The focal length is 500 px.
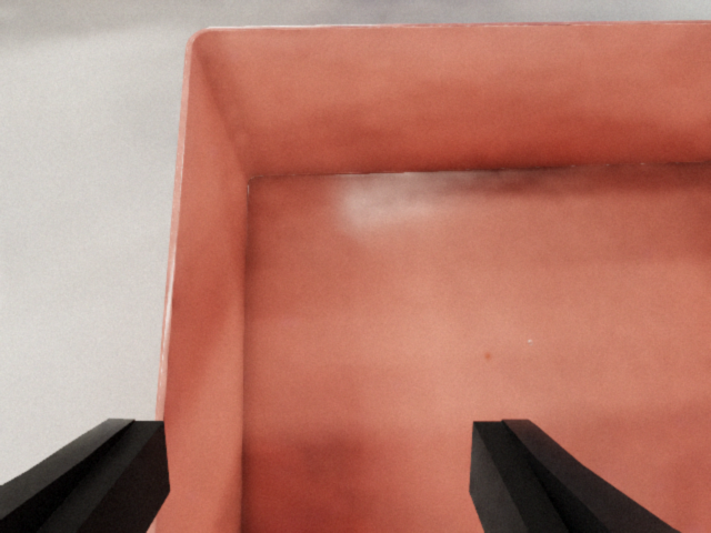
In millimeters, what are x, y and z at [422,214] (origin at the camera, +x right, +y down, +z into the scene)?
(39, -30, 293)

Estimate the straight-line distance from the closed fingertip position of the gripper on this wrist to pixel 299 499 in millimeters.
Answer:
129

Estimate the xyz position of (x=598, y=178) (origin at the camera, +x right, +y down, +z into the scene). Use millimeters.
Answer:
(148, -54, 308)

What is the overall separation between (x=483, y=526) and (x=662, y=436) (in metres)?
0.194

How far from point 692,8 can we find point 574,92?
0.683 feet

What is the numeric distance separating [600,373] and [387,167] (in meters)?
0.162

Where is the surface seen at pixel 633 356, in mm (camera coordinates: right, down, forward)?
(146, 48, 265)

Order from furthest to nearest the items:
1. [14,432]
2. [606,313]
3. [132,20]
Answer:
[132,20], [606,313], [14,432]

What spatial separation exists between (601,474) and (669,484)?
0.033 metres

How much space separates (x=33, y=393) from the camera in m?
0.247

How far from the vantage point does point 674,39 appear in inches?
9.06

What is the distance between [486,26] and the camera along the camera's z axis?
0.712 feet

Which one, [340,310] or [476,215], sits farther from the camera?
[476,215]

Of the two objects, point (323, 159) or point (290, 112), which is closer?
point (290, 112)

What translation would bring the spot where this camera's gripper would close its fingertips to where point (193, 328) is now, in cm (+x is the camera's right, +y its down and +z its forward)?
(-5.0, -2.0, 5.9)

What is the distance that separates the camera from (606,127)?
281 mm

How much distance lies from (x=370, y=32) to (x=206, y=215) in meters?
0.105

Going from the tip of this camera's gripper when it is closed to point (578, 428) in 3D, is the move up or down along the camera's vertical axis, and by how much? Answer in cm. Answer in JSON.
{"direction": "down", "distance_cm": 3.8}

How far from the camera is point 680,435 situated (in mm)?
250

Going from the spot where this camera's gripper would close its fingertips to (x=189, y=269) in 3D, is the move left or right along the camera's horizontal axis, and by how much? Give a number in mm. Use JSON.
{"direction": "left", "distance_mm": 52}

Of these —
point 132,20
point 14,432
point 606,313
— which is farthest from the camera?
point 132,20

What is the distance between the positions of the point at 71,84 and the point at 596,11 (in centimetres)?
36.5

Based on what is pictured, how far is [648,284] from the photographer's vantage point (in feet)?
0.923

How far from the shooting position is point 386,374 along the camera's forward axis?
256 mm

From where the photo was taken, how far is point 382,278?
0.276 m

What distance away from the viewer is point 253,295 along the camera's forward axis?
0.269 metres

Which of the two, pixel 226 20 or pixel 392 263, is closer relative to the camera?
pixel 392 263
